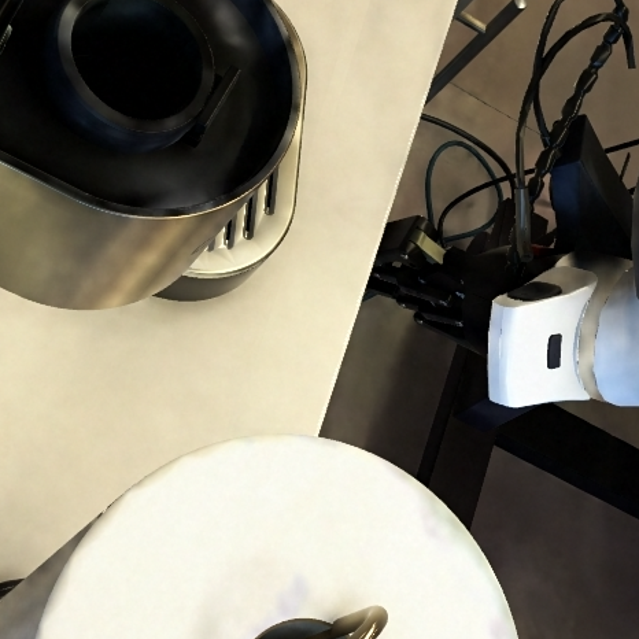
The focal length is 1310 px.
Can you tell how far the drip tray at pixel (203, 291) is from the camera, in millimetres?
734 mm
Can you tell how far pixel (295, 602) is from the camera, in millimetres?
368 mm
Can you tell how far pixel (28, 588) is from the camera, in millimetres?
396 mm
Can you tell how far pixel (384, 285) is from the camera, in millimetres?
925 mm
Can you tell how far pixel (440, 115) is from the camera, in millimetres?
1993 mm
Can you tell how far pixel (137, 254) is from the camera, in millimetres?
452 mm
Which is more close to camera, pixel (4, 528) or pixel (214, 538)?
pixel (214, 538)
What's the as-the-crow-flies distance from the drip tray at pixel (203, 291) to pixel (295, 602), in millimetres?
382 mm
